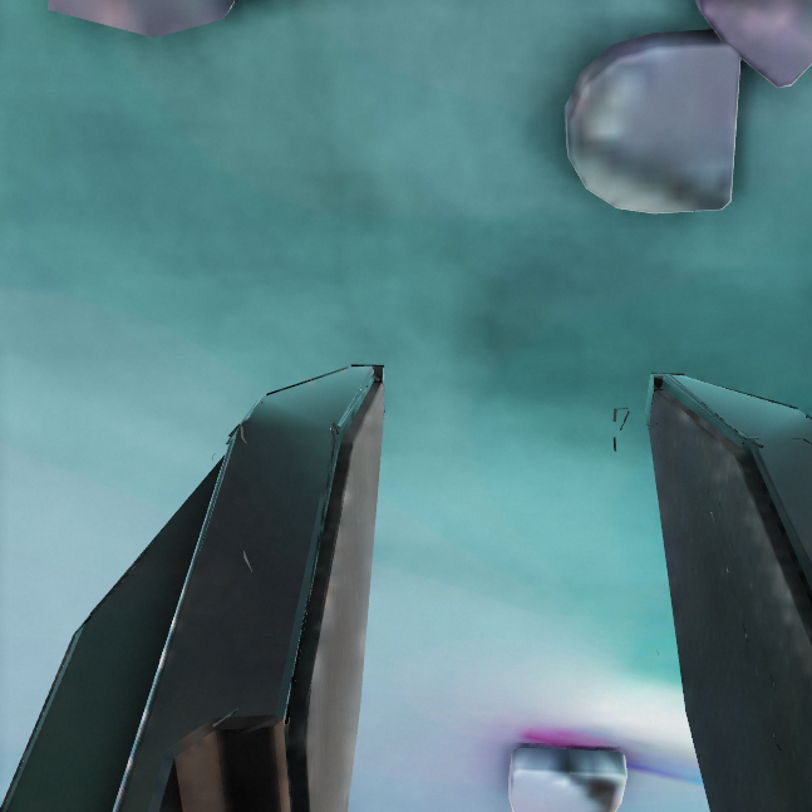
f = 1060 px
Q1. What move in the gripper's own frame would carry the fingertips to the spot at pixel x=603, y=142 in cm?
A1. Right by 0.9 cm, up by 2.0 cm, forward by 1.5 cm

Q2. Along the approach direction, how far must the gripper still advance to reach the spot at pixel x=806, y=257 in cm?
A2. 2.1 cm

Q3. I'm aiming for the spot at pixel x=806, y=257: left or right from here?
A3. Right

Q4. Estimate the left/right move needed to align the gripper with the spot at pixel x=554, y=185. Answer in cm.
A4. Right by 0.5 cm

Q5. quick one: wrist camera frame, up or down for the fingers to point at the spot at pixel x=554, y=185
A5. Up

